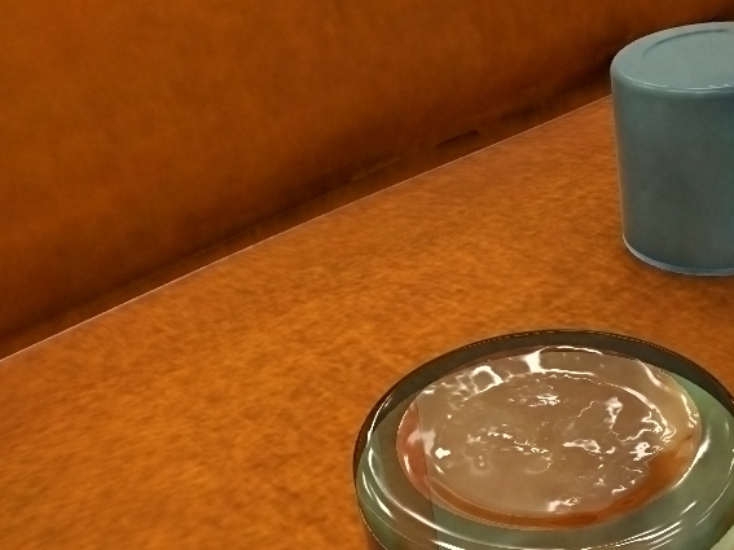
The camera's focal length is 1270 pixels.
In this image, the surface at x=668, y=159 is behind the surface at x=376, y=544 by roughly 24 cm.
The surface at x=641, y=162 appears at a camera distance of 52 cm.
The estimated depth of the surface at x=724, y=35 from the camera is 54 cm.
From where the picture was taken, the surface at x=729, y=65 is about 51 cm away.
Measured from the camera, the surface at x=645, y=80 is 50 cm away.
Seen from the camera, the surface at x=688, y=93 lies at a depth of 49 cm.
